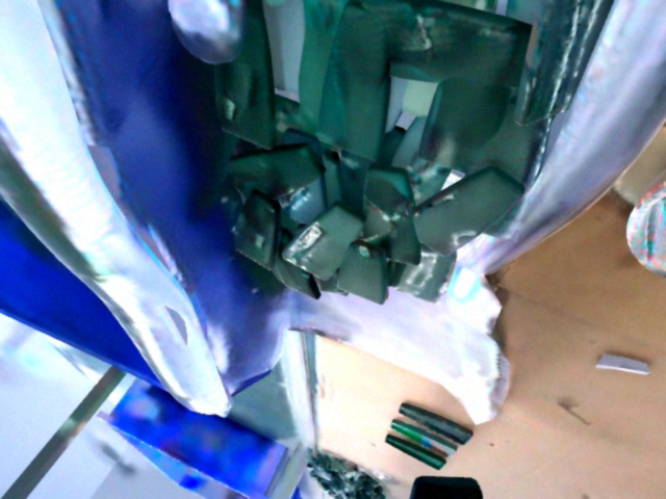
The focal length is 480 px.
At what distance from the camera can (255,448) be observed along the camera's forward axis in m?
1.039

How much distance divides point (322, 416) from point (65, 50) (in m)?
0.636

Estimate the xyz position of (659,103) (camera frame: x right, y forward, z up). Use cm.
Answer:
(10.8, 15.8, 4.9)

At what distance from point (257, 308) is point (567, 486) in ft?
1.245

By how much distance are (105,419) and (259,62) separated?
105.8cm

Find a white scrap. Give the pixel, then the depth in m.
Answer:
(636,368), 0.306 m

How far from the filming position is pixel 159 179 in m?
0.261

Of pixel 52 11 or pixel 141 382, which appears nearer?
pixel 52 11

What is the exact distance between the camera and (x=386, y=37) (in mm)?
204

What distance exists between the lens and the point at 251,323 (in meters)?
0.430

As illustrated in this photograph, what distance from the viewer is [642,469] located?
40.9cm

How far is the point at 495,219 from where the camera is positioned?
0.245m

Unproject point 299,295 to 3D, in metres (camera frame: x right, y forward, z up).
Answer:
(-0.031, 0.432, -0.042)

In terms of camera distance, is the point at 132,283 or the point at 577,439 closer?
the point at 132,283

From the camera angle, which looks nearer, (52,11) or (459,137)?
(52,11)

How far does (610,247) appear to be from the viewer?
252 millimetres

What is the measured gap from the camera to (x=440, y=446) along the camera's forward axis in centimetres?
57.6

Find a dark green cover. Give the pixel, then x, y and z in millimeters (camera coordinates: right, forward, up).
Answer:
[256,210], at (-50, 313, 26)

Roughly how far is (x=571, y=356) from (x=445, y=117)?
0.217 metres
